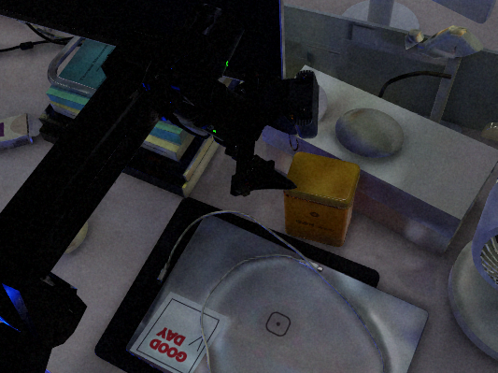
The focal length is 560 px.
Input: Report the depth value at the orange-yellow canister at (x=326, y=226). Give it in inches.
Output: Around 30.0 inches.
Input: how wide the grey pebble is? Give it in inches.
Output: Around 3.3 inches.
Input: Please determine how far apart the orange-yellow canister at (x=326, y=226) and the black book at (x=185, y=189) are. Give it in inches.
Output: Around 8.8 inches.
